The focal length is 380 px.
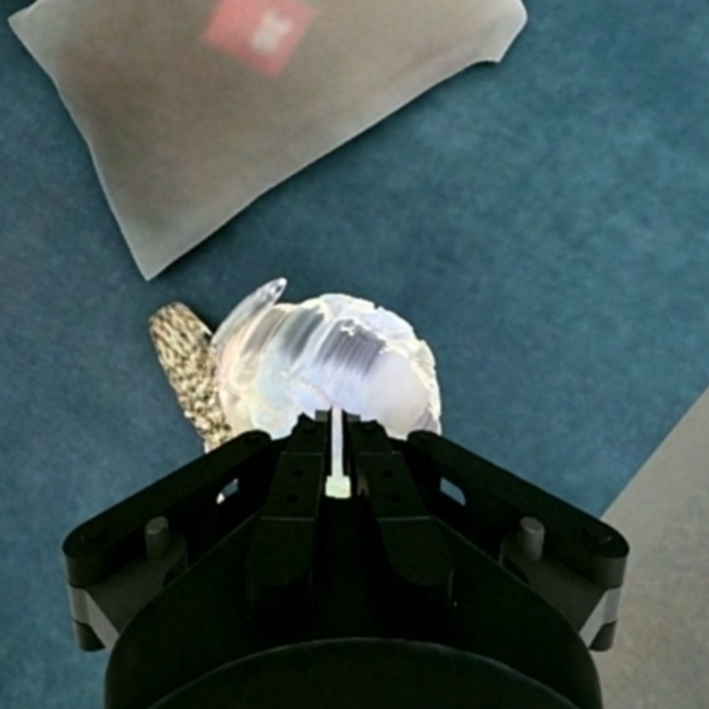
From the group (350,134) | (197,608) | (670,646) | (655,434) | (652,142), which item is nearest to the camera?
(197,608)

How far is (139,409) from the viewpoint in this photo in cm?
33.0

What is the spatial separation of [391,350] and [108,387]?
293 millimetres

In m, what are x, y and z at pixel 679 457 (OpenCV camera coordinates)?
(0.860, 0.248, 1.147)

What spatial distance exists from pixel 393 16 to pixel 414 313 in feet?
0.68

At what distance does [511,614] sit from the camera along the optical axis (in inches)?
3.14

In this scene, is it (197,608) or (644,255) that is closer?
(197,608)

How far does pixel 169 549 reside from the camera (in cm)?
9.5

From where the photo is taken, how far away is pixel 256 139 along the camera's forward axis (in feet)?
0.78

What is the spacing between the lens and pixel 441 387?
323mm

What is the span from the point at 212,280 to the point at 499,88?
0.27 metres

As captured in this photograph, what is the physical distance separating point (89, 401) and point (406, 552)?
1.154ft

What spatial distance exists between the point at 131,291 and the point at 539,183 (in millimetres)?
345

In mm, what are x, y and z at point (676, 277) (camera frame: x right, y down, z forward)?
(242, -64, 301)

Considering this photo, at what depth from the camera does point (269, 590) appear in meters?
0.07

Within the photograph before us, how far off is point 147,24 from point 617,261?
1.253 feet

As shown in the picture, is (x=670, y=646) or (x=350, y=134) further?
(x=670, y=646)

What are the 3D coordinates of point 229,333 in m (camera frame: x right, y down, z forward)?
(-0.061, -0.013, 0.176)

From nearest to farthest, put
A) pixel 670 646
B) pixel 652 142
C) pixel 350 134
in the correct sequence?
pixel 350 134 → pixel 652 142 → pixel 670 646

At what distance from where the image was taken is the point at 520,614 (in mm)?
80

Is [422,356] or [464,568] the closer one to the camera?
[464,568]

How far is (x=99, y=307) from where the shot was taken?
30.7 centimetres

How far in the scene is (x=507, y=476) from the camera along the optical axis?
11.5cm
